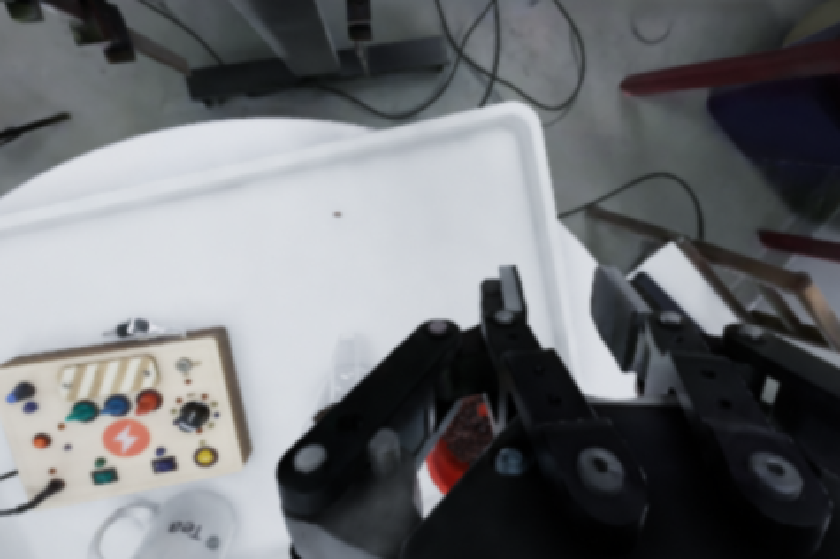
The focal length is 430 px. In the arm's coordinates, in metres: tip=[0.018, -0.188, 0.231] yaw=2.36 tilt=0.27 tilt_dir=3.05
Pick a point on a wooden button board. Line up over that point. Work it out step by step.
Wooden button board: at (193, 386)
Going straight down, the gripper lands at: (439, 208)
Error right in the picture ≈ -0.247 m
Error up in the picture ≈ -0.168 m
Picture right, in the arm's axes = (cos(yaw), sin(yaw)) = (cos(2.36), sin(2.36)) = (-0.710, 0.704)
Picture up, in the arm's axes = (-sin(yaw), cos(yaw)) = (-0.704, -0.710)
Move = error right × picture right + error up × picture up = -0.247 × (-0.710, 0.704) + (-0.168) × (-0.704, -0.710) = (0.294, -0.055) m
New position = tip + move = (0.018, -0.188) + (0.294, -0.055) = (0.312, -0.243) m
Distance to move = √(0.294² + (-0.055)²) = 0.299 m
Lined up already (within 0.02 m)? 0.299 ≥ 0.02, so no
